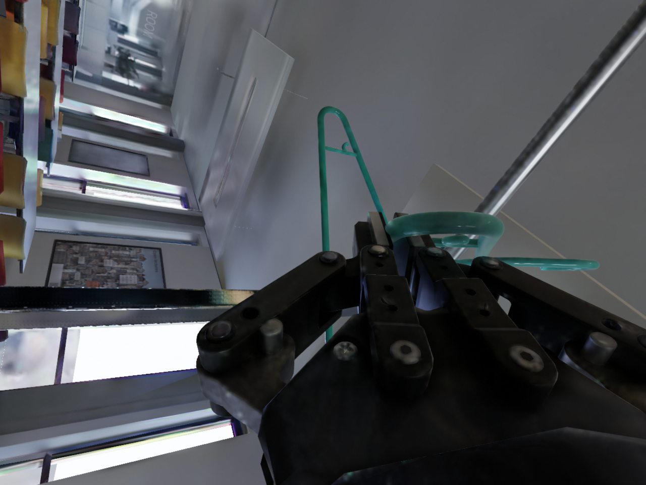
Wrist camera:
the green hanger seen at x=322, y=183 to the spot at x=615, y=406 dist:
36.6 centimetres
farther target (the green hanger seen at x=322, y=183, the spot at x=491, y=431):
The green hanger seen at x=322, y=183
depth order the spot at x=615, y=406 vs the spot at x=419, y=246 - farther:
The spot at x=419, y=246
